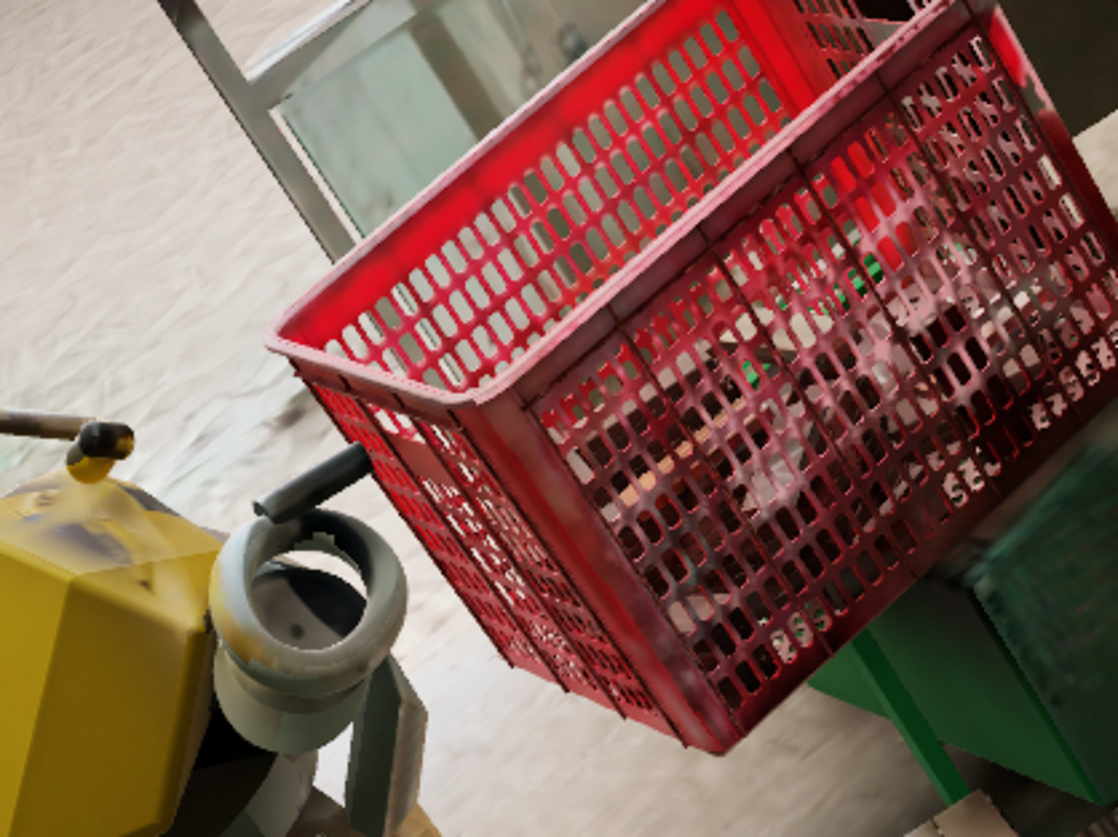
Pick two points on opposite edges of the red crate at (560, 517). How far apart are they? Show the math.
True size ≈ 67.2 cm
Opposite edges: (446, 580), (1039, 80)
Apparent size = √((1039 - 446)² + (580 - 80)²) = 776 px
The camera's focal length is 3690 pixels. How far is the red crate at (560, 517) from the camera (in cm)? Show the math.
Depth = focal length × true size / apparent size = 3690 × 67.2 / 776 = 319.5 cm
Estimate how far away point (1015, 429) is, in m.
3.173
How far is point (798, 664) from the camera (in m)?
3.059
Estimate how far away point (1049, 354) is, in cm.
327.4
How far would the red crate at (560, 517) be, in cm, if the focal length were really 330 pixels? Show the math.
Depth = focal length × true size / apparent size = 330 × 67.2 / 776 = 28.6 cm
